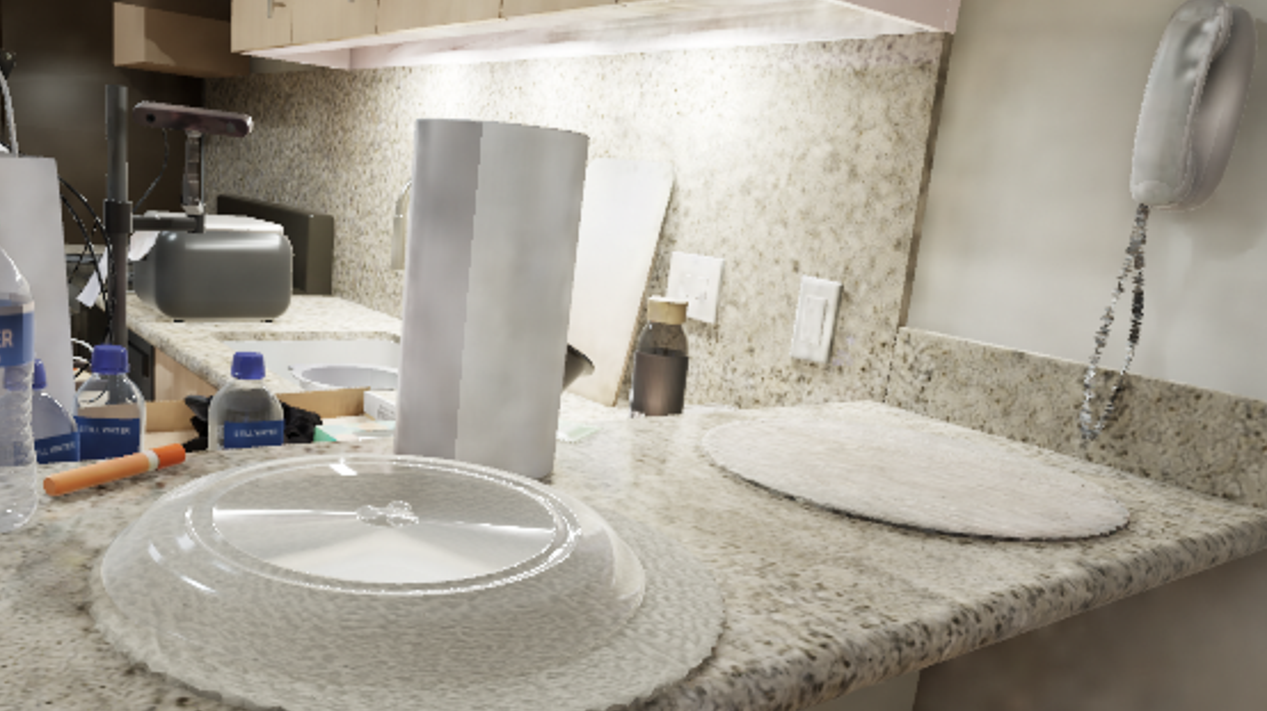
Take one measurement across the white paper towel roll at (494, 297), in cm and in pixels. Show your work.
Actual span ≈ 13.6 cm
Edges: (404, 288), (571, 306)
Apparent span = √((571 - 404)² + (306 - 288)²) = 168 px
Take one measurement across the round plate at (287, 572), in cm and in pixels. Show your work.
Actual span ≈ 31.4 cm
Edges: (100, 568), (642, 568)
Apparent span = 642 - 100 = 542 px
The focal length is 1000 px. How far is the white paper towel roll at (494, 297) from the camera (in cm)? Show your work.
Distance = focal length × actual span / apparent span = 1000 × 13.6 / 168 = 81.0 cm
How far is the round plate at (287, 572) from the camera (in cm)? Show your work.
Distance = focal length × actual span / apparent span = 1000 × 31.4 / 542 = 57.9 cm
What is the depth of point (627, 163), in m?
1.697
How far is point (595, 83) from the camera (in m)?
1.766
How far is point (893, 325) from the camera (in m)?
1.309
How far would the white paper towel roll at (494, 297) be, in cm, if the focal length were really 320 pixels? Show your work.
Distance = focal length × actual span / apparent span = 320 × 13.6 / 168 = 25.9 cm
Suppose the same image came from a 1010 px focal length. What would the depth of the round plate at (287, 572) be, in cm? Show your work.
Distance = focal length × actual span / apparent span = 1010 × 31.4 / 542 = 58.5 cm
